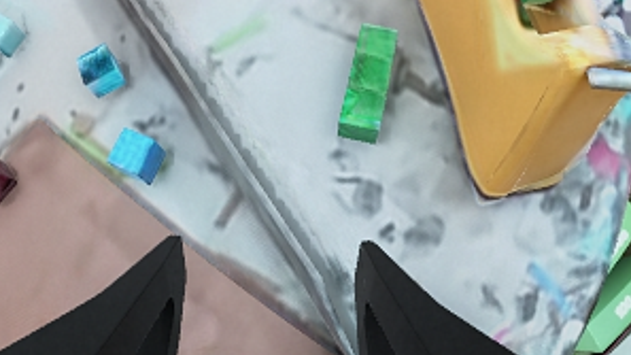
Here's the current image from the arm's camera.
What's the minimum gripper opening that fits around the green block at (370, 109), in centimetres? Around 2.1 centimetres.
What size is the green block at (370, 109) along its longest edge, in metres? Around 0.062 metres.
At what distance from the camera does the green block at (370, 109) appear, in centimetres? Around 22.3 centimetres.
